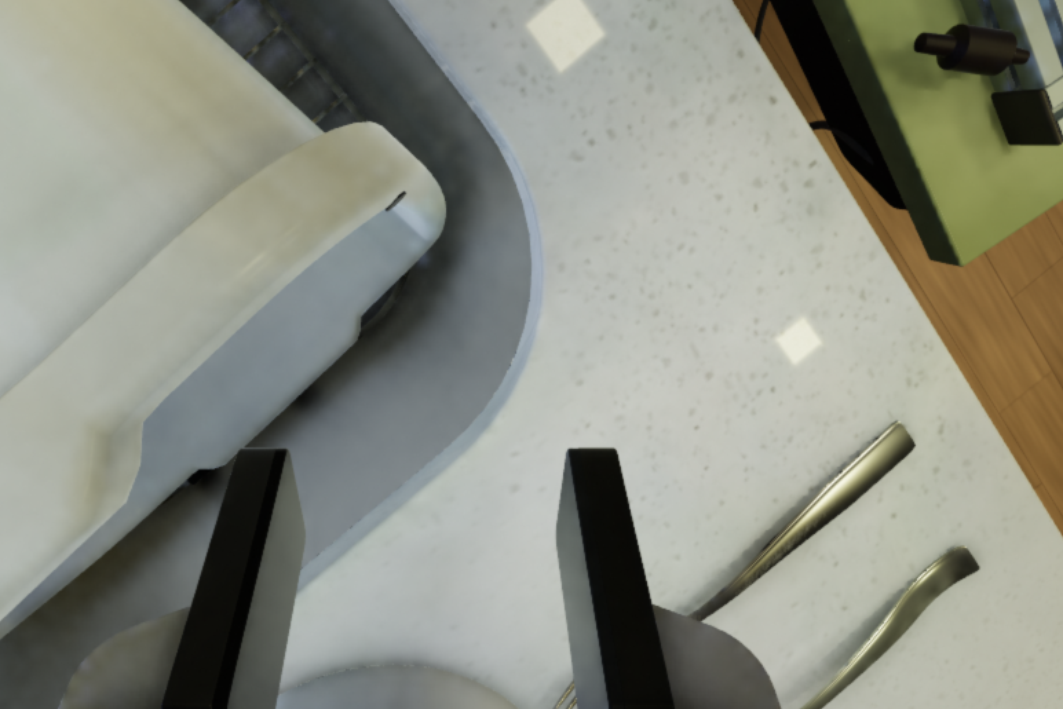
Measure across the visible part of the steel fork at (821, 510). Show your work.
Physical size: about 12.2 cm
Endpoints: (708, 616), (907, 432)
Size in the image = sqrt((907 - 708)^2 + (616 - 432)^2) = 271 px
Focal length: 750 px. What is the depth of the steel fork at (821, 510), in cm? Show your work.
Depth = focal length * physical size / size in the image = 750 * 12.2 / 271 = 33.8 cm
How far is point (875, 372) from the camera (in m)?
0.333
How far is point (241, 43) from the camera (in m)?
0.479
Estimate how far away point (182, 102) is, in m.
0.167
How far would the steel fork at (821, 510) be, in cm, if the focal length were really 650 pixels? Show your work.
Depth = focal length * physical size / size in the image = 650 * 12.2 / 271 = 29.3 cm
